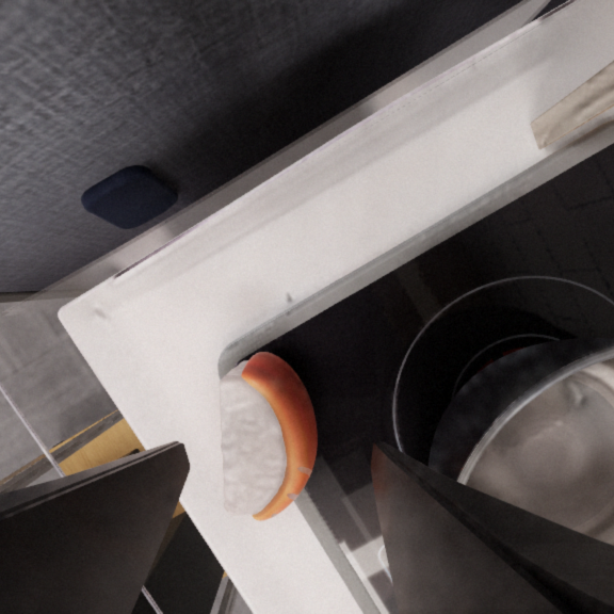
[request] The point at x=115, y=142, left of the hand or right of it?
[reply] left
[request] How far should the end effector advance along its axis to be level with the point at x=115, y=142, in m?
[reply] 0.143 meters
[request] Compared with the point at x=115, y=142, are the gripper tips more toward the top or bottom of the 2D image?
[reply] bottom
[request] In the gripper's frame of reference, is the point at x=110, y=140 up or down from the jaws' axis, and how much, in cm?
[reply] 7.7 centimeters up
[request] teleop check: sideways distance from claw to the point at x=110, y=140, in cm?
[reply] 10.3 centimeters left
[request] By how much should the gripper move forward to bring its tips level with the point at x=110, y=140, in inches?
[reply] 5.5 inches
